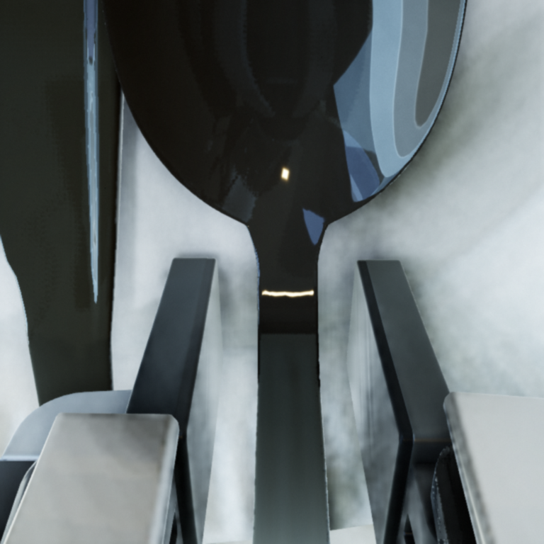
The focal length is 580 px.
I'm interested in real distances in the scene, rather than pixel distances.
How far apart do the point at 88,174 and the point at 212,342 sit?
2.9cm

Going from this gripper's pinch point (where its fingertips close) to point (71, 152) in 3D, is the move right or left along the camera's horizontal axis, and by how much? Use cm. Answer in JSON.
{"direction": "left", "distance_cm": 2.7}

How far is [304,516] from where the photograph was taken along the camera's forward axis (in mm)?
106

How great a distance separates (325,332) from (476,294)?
2.7 centimetres

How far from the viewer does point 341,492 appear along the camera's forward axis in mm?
112

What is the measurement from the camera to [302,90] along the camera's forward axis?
72mm

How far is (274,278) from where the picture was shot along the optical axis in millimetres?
77

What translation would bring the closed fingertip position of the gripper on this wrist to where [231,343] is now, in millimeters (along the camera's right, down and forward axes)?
(-10, 6, 11)

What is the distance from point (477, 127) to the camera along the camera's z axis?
0.078 metres

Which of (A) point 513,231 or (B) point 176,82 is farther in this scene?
(A) point 513,231

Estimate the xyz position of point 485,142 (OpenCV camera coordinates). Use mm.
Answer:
(30, -18, 79)

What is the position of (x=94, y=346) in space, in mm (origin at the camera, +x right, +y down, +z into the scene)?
(-26, 11, 85)

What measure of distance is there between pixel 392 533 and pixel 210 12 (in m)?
0.062

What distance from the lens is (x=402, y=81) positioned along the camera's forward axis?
0.215 feet

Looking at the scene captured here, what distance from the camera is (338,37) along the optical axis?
6.7 centimetres

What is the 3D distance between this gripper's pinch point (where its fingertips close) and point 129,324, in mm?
28

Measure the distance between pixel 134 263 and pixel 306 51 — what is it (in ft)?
0.143

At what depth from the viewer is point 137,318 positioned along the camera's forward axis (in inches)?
3.97

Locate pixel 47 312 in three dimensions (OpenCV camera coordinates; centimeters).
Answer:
(-3.2, 0.6, 8.2)

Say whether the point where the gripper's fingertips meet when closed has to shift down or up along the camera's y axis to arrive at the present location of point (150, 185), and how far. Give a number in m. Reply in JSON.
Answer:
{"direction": "up", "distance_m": 0.019}

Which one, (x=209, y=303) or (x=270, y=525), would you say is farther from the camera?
(x=270, y=525)

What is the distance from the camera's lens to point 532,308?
0.091m

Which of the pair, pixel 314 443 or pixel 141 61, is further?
pixel 314 443
